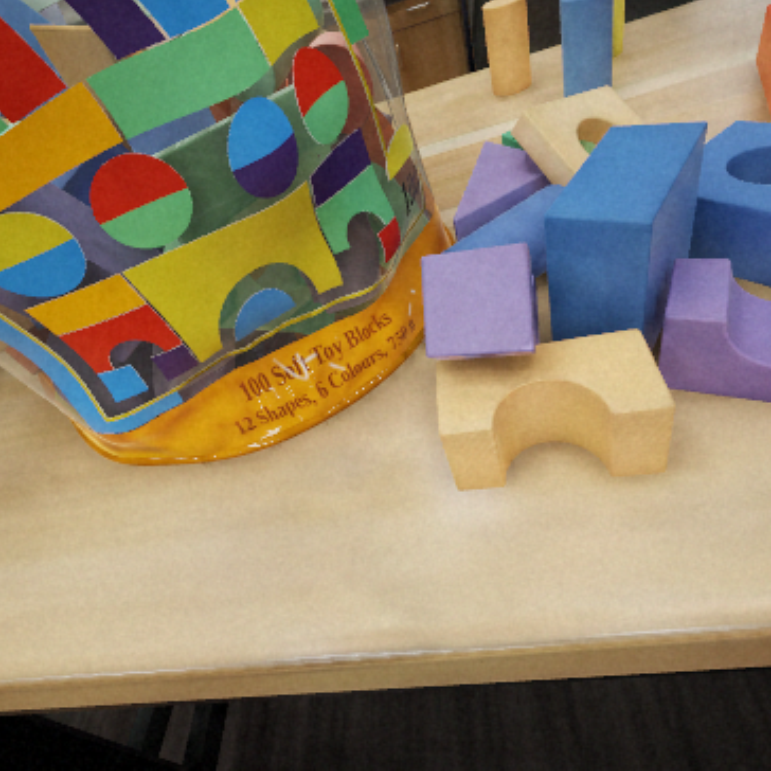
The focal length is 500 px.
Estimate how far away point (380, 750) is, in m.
1.00
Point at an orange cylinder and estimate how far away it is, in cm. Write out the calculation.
Pixel: (505, 51)
Endpoints: (487, 46), (529, 43)
Span in pixels = sqrt((529 - 487)^2 + (46 - 43)^2) = 42 px
True span ≈ 3.8 cm
Depth = focal length * true span / span in pixels = 500 * 3.8 / 42 = 45.2 cm
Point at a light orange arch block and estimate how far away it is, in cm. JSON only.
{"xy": [536, 401], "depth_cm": 18.8}
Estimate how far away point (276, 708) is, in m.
1.11
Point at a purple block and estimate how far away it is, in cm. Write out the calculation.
Pixel: (458, 327)
Endpoints: (423, 305), (537, 298)
Span in pixels = sqrt((537 - 423)^2 + (305 - 298)^2) = 114 px
True span ≈ 4.2 cm
Depth = focal length * true span / span in pixels = 500 * 4.2 / 114 = 18.4 cm
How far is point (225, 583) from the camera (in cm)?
20.2
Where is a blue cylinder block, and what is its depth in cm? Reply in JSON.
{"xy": [598, 13], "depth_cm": 38.4}
